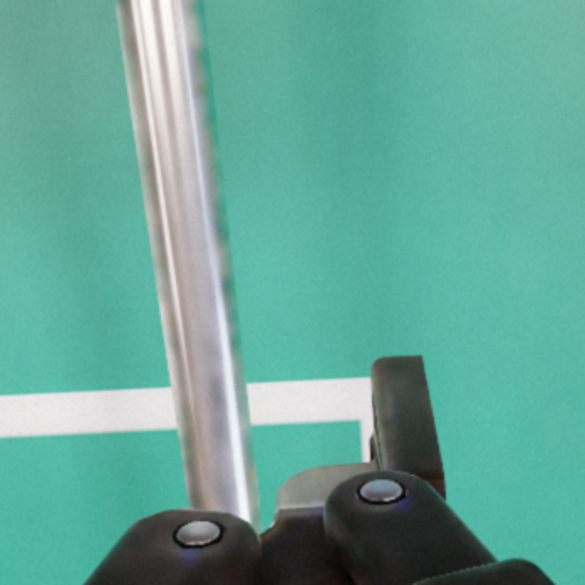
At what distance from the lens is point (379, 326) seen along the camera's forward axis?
1.091ft

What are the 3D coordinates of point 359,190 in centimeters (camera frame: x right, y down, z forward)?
(1.8, -2.7, 31.5)

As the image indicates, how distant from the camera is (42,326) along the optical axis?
1.104 feet

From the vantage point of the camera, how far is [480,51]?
0.298m

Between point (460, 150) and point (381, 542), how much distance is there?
20.9 centimetres

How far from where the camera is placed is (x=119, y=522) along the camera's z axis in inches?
14.39

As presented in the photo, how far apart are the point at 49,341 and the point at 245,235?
0.065 m

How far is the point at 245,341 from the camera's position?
0.336m

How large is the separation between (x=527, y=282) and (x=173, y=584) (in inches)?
9.07

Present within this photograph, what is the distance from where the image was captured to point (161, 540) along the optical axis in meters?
0.116

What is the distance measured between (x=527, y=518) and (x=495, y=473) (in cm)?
2.0

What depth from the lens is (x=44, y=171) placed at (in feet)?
1.038

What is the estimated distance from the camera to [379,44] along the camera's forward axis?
29.8cm

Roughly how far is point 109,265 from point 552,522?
0.152 meters

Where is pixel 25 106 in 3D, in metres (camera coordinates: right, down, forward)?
(-0.067, -0.047, 0.309)

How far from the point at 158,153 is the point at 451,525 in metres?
0.127

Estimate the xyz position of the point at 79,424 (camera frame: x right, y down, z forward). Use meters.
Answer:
(-0.062, 0.039, 0.351)

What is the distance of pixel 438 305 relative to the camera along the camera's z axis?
1.080 ft
